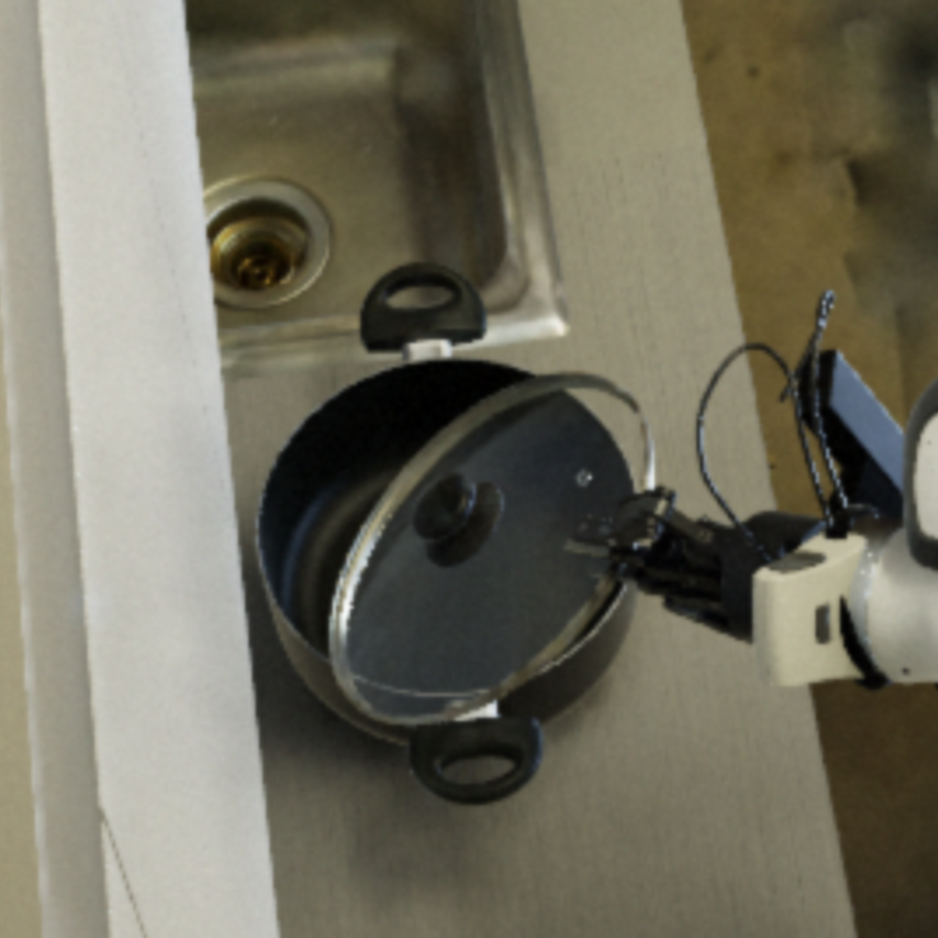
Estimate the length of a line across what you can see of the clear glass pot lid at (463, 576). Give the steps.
True size: about 24.6 cm
Edges: (346, 694), (636, 404)
Apparent size = sqrt((636 - 346)^2 + (694 - 404)^2) = 410 px
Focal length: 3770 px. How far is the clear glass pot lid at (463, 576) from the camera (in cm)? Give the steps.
Distance = focal length * true size / apparent size = 3770 * 24.6 / 410 = 226.2 cm
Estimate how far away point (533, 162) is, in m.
2.66
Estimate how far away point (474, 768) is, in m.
2.42
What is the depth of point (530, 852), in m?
2.38
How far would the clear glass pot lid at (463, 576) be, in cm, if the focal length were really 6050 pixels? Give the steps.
Distance = focal length * true size / apparent size = 6050 * 24.6 / 410 = 363.0 cm
